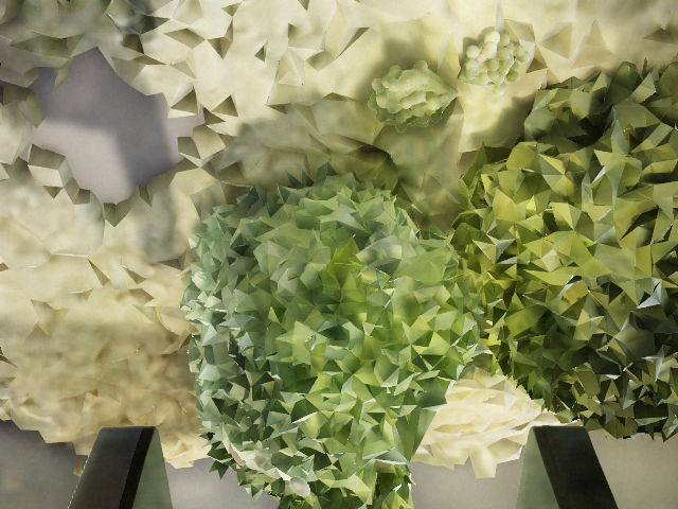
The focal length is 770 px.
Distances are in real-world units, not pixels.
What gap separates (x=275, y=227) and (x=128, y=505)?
0.04m

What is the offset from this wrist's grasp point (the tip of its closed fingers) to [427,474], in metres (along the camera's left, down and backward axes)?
(-0.017, 0.014, -0.046)

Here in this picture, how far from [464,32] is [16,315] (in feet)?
0.26

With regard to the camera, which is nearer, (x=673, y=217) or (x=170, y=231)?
(x=673, y=217)

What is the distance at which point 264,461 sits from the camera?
0.11 m

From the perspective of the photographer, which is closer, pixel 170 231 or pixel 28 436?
pixel 170 231

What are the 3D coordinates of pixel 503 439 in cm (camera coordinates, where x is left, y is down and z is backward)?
(-3.1, 3.5, -14.7)

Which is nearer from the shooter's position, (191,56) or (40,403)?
(191,56)

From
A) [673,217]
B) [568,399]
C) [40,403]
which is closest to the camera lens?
[673,217]

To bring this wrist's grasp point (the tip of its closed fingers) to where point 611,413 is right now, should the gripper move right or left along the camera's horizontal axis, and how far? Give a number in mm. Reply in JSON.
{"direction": "right", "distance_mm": 38}

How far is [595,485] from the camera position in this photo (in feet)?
0.29

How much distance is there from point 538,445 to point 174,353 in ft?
0.21

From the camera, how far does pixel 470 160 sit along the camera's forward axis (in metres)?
0.10

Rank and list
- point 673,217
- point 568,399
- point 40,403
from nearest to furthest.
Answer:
1. point 673,217
2. point 568,399
3. point 40,403

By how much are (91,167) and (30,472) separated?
0.06m

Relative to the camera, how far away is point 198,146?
108mm

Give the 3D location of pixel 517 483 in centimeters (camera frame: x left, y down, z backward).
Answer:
(-3.3, 4.2, -14.4)

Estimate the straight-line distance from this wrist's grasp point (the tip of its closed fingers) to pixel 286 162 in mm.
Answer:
42

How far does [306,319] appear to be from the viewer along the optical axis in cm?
9.1

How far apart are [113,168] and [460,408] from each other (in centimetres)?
7.2

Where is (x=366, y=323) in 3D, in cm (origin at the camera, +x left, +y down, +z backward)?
(-0.3, 0.8, -8.9)

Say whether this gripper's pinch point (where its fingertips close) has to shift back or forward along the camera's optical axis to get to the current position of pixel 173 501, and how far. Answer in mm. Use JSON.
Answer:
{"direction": "forward", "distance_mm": 42}

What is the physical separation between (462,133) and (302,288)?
0.03 m

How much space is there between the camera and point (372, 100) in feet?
0.32

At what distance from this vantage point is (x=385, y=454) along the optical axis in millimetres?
106

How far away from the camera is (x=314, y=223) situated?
0.10 metres

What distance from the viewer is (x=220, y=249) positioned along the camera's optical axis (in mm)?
109
